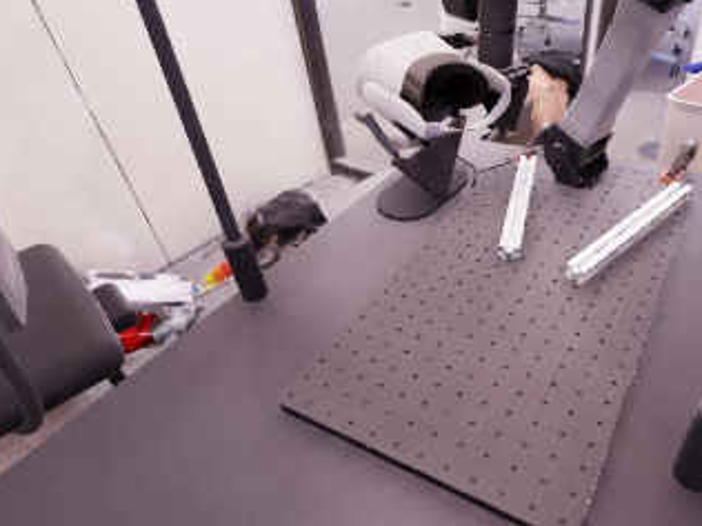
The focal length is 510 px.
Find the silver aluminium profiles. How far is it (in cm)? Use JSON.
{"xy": [598, 260], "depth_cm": 59.8}
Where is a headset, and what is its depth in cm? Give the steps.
Position in the image: (389, 76)
Opposite edges: (367, 53), (488, 125)
Apparent size = √((488 − 367)² + (125 − 53)²) = 141 px
Actual size ≈ 18.4 cm
Depth = focal length × actual size ÷ apparent size = 510 × 18.4 ÷ 141 = 66.6 cm
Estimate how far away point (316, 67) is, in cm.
237.9
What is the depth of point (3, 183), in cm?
162.0
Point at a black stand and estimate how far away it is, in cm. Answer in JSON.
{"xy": [420, 198], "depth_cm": 80.2}
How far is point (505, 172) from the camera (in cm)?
83.3
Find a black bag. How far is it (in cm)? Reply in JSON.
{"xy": [278, 229], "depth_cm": 207.2}
